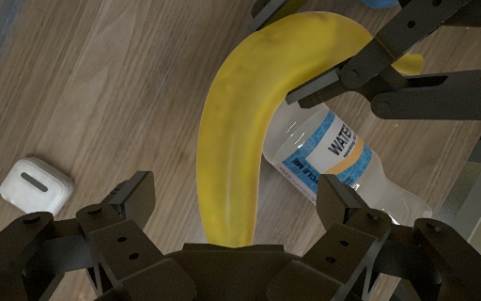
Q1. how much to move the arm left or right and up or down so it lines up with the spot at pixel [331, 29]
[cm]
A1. 4.9 centimetres to the right and 7.9 centimetres up in the gripper frame.

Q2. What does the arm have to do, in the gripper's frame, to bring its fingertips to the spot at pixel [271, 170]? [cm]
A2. Using the gripper's own axes, the move from the fingertips to the spot at pixel [271, 170] is 3.3 centimetres to the right, 4.3 centimetres down and 12.5 centimetres forward.

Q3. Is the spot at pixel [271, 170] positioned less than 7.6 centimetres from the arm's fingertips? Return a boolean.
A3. False

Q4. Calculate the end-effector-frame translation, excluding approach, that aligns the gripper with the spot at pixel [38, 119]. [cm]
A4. 19.3 centimetres to the left and 0.8 centimetres up should do it.

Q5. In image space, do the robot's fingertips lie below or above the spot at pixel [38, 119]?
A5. In the image, the robot's fingertips are below the spot at pixel [38, 119].

